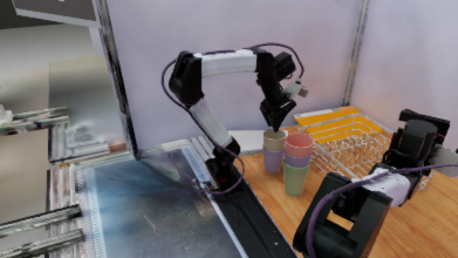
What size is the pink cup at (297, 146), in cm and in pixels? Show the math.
Physical size ≈ 8.2 cm
Opposite edges: (284, 146), (312, 146)
Size in pixels = 312 - 284 = 28 px
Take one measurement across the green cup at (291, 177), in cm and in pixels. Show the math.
Physical size ≈ 7.1 cm
Opposite edges: (283, 176), (305, 180)
Size in pixels = √((305 - 283)² + (180 - 176)²) = 22 px
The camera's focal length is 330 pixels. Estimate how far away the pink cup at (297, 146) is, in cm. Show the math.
Distance = focal length × physical size / size in pixels = 330 × 8.2 / 28 = 96.6 cm
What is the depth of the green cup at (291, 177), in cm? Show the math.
Distance = focal length × physical size / size in pixels = 330 × 7.1 / 22 = 106.5 cm
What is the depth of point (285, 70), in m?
1.048
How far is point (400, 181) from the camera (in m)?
0.564
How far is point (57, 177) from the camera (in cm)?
118.4
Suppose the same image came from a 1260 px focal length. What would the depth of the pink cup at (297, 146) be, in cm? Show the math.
Distance = focal length × physical size / size in pixels = 1260 × 8.2 / 28 = 369.0 cm
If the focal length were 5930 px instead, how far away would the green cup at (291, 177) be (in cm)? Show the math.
Distance = focal length × physical size / size in pixels = 5930 × 7.1 / 22 = 1913.8 cm
